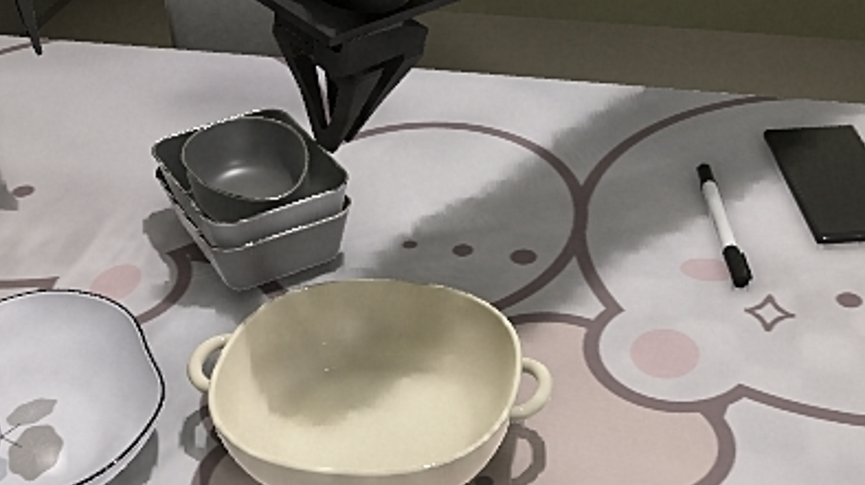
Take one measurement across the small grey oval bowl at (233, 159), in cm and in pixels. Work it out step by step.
Actual span ~ 8.3 cm
Edges: (189, 183), (307, 146)
Span in pixels = sqrt((307 - 189)**2 + (183 - 146)**2) = 124 px
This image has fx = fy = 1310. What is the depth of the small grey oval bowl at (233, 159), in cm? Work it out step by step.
Depth = focal length * actual span / span in pixels = 1310 * 8.3 / 124 = 87.7 cm
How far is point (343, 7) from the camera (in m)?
0.678
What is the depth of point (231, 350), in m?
0.749
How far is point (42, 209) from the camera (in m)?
0.965
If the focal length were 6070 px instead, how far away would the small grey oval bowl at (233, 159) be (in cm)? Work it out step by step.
Depth = focal length * actual span / span in pixels = 6070 * 8.3 / 124 = 406.3 cm
